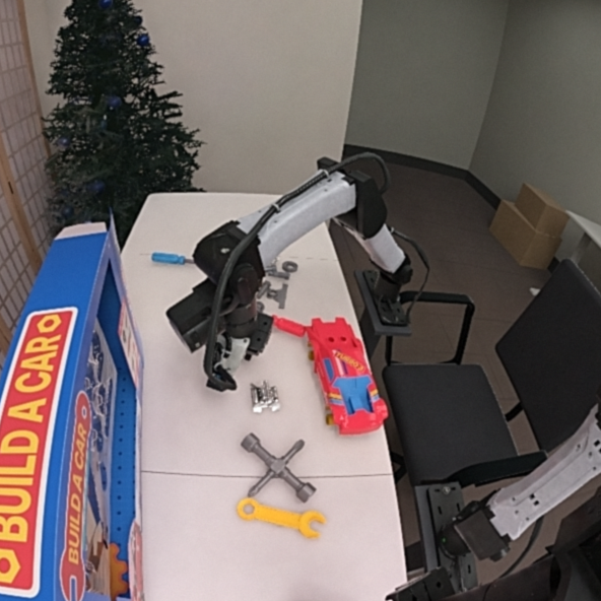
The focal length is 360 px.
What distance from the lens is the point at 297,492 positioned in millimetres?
485

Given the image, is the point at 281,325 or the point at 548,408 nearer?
the point at 281,325

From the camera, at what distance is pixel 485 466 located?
64.0 centimetres

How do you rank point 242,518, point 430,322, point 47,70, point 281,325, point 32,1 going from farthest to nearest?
point 430,322, point 47,70, point 32,1, point 281,325, point 242,518

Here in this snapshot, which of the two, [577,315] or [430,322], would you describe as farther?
[430,322]

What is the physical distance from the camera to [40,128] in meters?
1.21

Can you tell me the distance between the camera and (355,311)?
79.16 inches

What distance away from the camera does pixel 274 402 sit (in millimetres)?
613

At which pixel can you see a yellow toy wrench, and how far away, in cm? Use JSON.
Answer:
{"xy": [262, 515], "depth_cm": 46.4}

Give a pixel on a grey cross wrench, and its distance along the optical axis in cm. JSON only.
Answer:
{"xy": [250, 441], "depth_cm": 53.1}

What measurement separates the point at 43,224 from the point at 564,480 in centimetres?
187.8

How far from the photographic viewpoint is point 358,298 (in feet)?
6.88

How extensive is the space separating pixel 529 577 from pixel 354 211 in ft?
1.68

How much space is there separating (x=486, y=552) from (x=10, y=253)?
5.397 feet

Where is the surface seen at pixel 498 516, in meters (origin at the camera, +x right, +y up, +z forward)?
(0.265, -0.248, 0.352)

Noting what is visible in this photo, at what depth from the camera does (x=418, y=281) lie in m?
2.35

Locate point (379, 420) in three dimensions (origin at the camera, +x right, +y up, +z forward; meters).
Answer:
(0.140, -0.199, 0.587)

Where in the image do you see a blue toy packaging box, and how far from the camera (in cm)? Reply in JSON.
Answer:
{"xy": [49, 469], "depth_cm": 19.3}

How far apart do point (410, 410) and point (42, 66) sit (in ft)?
7.10

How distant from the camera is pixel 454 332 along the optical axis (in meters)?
2.03
